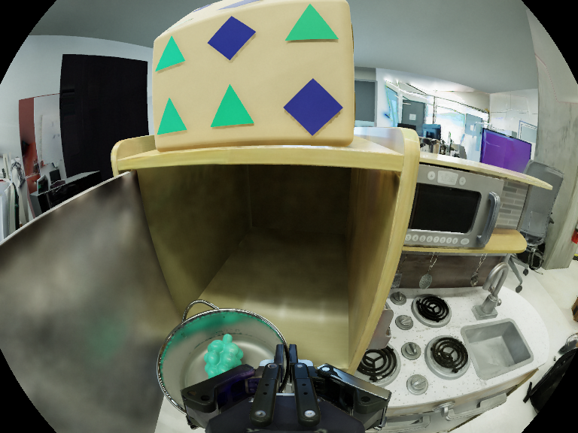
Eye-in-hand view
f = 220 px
Q: Estimate the camera's range to the tap spout @ 494,271. Roughly is fine.
A: Approximately 15 inches
Q: i need the depth for pixel 209,236
Roughly is fine.
A: Approximately 15 inches
Q: What's the camera depth reading for pixel 416,216? Roughly is fine.
A: Approximately 15 inches
